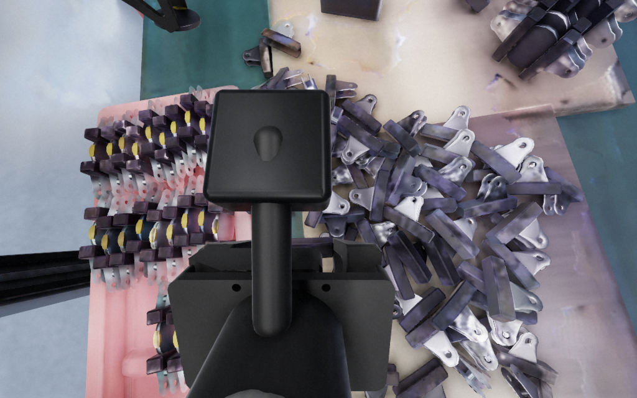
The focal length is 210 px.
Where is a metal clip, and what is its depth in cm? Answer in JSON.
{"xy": [365, 196], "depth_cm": 25.4}
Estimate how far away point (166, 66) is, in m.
0.356
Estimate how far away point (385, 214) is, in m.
0.254
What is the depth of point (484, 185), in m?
0.241
